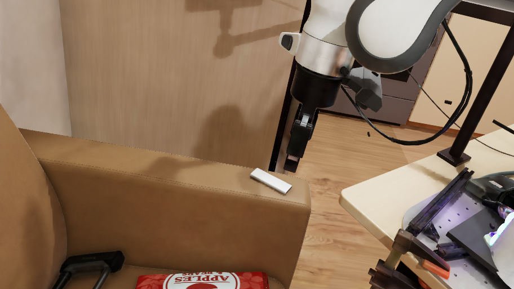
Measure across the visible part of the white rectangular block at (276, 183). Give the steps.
Actual size ≈ 9.3 cm
Endpoints: (253, 171), (289, 190)
Size in pixels = √((289 − 253)² + (190 − 171)²) = 41 px
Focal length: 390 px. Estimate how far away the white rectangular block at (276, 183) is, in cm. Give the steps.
Depth = focal length × actual size ÷ size in pixels = 390 × 9.3 ÷ 41 = 88.5 cm
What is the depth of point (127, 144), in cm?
136.4
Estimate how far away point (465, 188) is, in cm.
90.7
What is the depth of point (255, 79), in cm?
124.2
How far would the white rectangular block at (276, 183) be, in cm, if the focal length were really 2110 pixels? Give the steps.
Depth = focal length × actual size ÷ size in pixels = 2110 × 9.3 ÷ 41 = 478.6 cm
